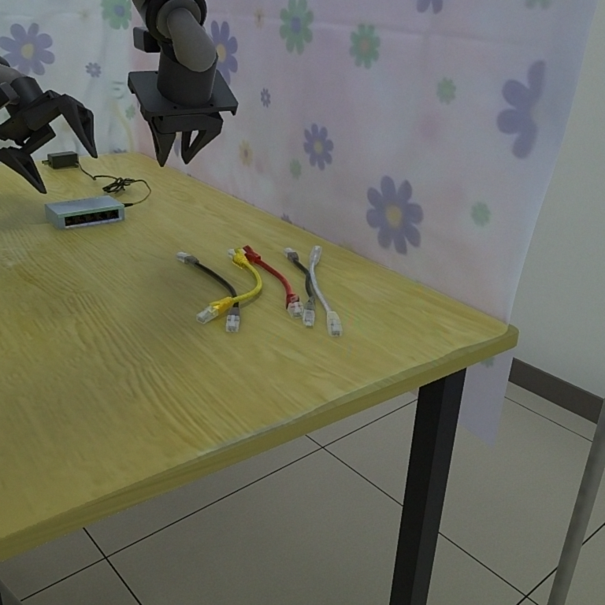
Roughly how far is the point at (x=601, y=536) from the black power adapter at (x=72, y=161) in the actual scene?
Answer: 1.37 m.
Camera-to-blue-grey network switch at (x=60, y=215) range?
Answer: 0.93 m.
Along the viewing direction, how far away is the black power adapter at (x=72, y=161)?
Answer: 1.26 m.
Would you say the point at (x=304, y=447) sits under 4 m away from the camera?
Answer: Yes.
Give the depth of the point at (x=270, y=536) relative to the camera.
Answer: 1.42 m.
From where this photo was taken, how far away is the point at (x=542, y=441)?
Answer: 1.78 m.
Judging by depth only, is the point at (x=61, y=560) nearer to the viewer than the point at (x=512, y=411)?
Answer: Yes.
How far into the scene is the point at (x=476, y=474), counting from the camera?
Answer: 1.64 m.
